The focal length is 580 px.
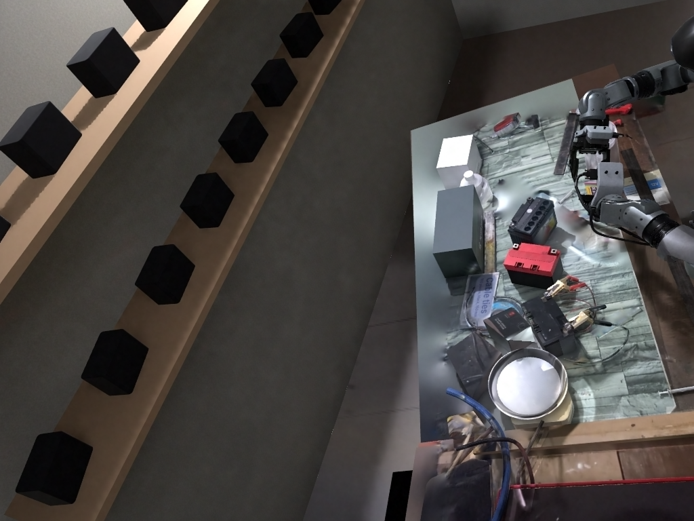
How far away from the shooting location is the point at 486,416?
1.182 m

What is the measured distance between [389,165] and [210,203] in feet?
4.472

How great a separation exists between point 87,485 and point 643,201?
1179 mm

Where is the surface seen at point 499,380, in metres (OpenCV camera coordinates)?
(0.330, 0.261, 1.254)

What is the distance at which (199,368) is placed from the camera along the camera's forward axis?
5.350ft

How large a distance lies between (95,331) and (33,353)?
0.498ft

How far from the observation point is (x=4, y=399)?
116.5 cm

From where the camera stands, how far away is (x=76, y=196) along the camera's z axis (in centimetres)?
102.5

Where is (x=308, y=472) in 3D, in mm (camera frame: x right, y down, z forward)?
(-142, 771, 2103)

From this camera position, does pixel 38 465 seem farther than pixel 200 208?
No

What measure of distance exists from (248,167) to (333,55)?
47.8cm

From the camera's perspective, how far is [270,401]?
1.911 meters

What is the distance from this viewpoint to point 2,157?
1.158m

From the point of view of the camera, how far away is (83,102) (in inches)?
48.89

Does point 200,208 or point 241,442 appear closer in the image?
point 200,208

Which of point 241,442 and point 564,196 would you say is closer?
point 564,196

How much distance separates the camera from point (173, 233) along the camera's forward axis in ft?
5.003
